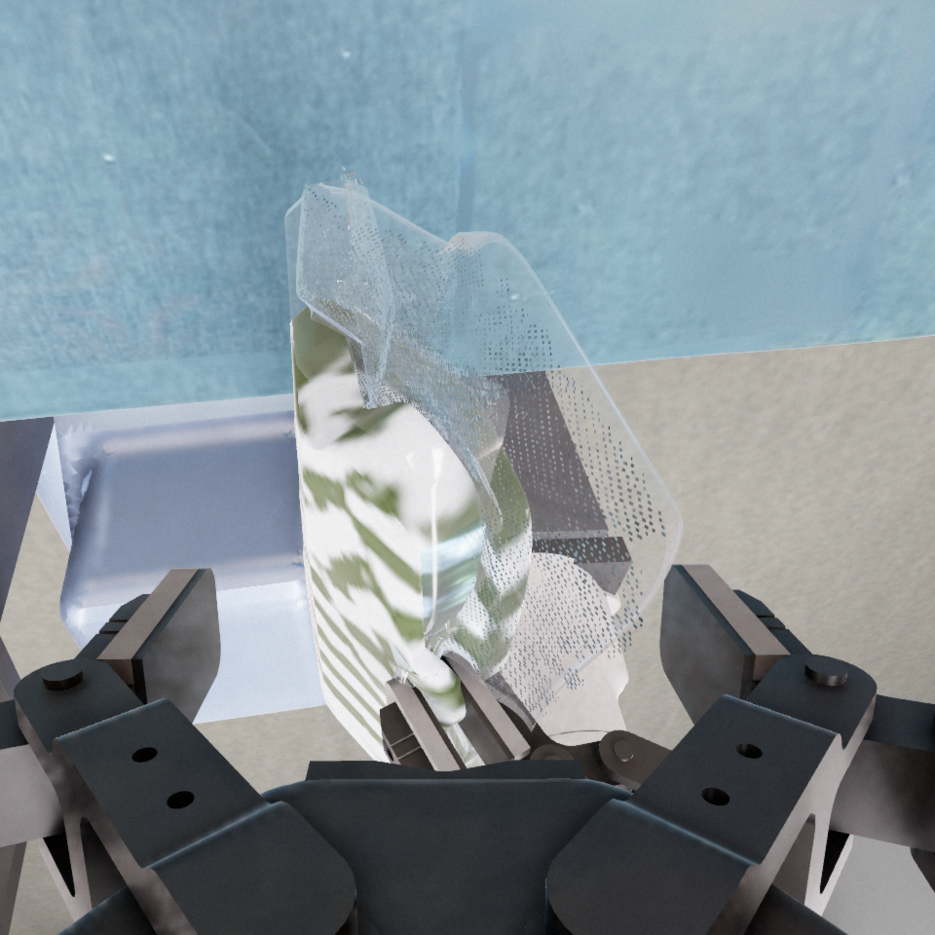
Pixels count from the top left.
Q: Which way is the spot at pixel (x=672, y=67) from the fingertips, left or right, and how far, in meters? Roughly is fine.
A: The side-to-side move that centers the gripper on the spot at pixel (x=672, y=67) is 0.11 meters to the right.
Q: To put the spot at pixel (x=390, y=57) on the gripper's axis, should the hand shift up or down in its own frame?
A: In the gripper frame, pointing straight at the spot at pixel (x=390, y=57) requires the gripper to move up.
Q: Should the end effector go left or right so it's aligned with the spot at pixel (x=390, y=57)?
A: To line up with the spot at pixel (x=390, y=57), the gripper must shift left.
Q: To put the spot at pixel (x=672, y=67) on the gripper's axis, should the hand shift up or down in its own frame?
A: To aim directly at the spot at pixel (x=672, y=67), the end effector must shift, in its own frame, up.
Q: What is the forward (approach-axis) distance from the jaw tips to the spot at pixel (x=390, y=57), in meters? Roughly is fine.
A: Along the gripper's pointing direction, the spot at pixel (x=390, y=57) lies ahead of the fingertips by 0.24 meters.
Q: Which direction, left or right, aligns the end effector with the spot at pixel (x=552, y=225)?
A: In the photo, the spot at pixel (x=552, y=225) is found to the right of the gripper.
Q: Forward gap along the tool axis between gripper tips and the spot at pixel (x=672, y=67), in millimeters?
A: Along the tool axis, the spot at pixel (x=672, y=67) sits beyond the tool tip by 267 millimeters.
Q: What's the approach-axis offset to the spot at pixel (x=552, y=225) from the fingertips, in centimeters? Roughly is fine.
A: Projected onto the approach axis, the distance from the fingertips to the spot at pixel (x=552, y=225) comes to 30 centimeters.
